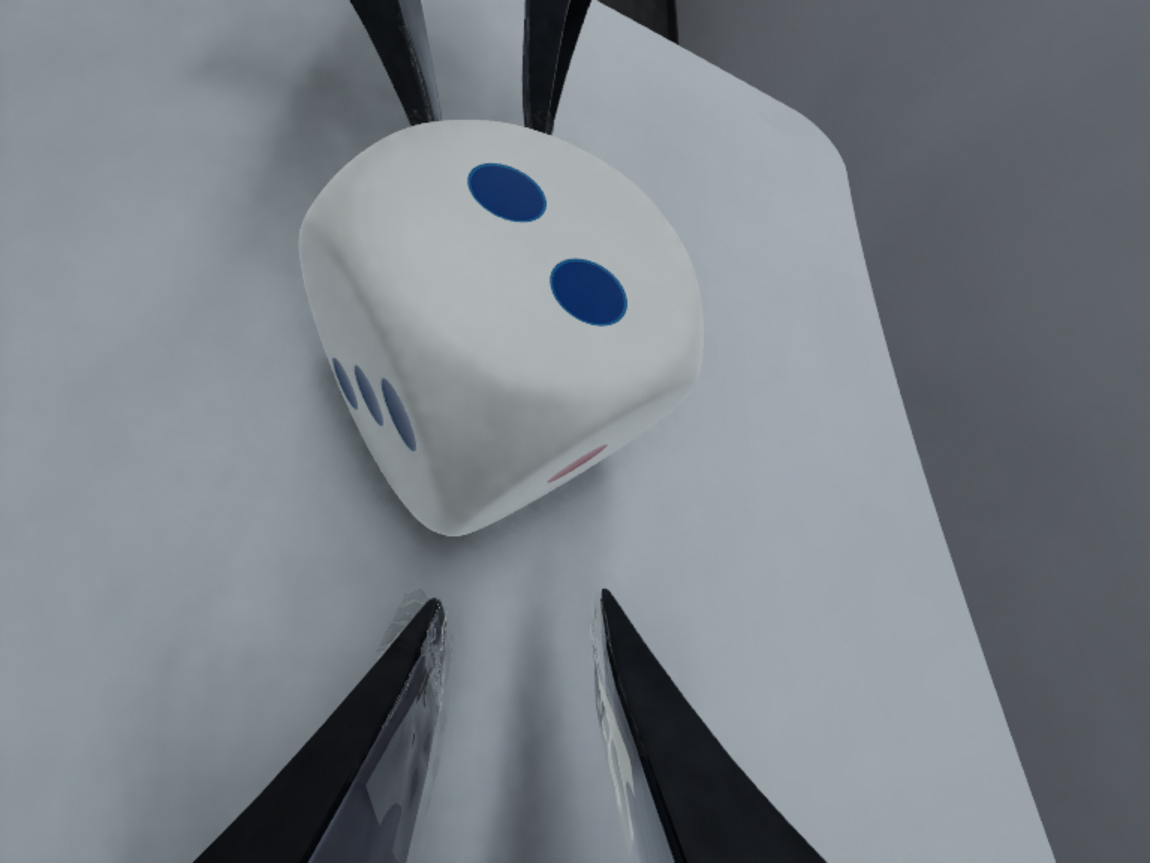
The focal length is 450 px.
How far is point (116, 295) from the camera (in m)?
0.14
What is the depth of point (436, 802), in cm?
11.8
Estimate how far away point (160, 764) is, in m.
0.10
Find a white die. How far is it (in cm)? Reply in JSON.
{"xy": [565, 309], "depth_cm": 9.1}
